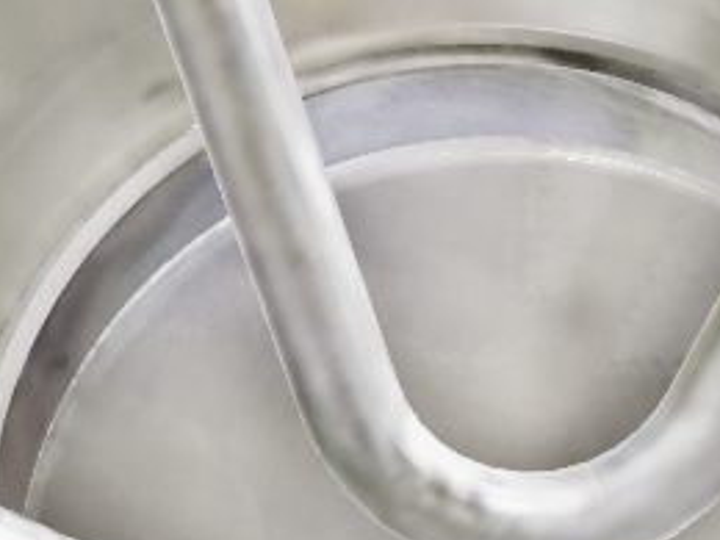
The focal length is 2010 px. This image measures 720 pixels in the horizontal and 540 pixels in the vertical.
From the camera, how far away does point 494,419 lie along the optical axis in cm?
16.5

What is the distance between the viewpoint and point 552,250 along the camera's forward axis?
163 millimetres

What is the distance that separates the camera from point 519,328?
0.16 metres

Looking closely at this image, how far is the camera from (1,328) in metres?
0.19

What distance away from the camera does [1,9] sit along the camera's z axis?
18.8 centimetres

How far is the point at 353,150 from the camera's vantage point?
17.4cm

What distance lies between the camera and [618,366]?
0.17m

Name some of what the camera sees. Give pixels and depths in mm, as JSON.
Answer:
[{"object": "grate", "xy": [211, 1], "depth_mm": 132}]

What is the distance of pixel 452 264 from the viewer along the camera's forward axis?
6.40 inches
